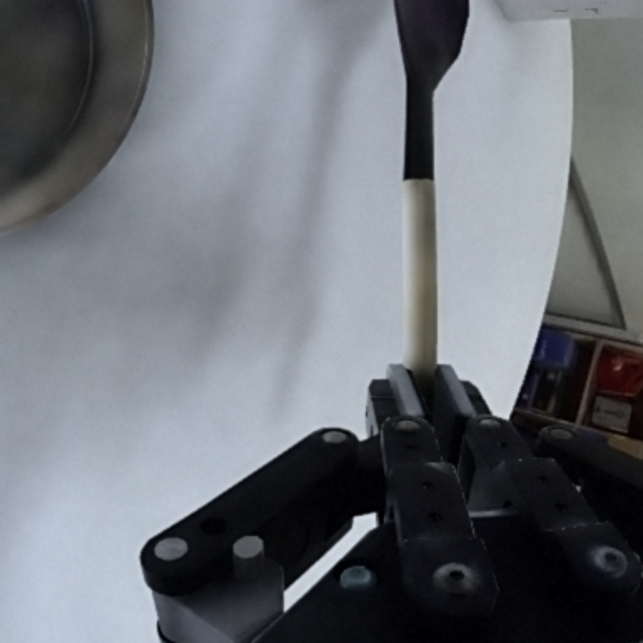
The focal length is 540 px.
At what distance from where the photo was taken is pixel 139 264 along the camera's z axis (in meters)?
0.16

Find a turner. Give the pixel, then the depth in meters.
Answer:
(438, 12), 0.171 meters

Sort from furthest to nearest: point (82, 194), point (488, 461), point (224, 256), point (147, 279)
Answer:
1. point (224, 256)
2. point (147, 279)
3. point (82, 194)
4. point (488, 461)

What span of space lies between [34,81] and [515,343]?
14.69 inches

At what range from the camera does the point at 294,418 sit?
0.22m

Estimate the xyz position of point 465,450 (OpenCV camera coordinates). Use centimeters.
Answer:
(3.6, 3.2, 12.7)

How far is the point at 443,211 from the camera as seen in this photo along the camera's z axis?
0.927 feet

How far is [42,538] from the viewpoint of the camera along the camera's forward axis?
143 mm

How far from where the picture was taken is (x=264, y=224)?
0.19 m

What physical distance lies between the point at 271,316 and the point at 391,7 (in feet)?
0.51

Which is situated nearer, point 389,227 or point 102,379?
point 102,379

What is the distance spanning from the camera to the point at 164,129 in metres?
0.15

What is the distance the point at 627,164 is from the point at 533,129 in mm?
655

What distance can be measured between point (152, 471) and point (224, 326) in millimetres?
57

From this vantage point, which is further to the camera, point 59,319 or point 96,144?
point 59,319

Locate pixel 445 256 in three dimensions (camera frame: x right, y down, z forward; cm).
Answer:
(6.9, -3.6, 29.2)

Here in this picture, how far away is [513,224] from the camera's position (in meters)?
0.36

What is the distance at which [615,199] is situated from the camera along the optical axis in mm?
989
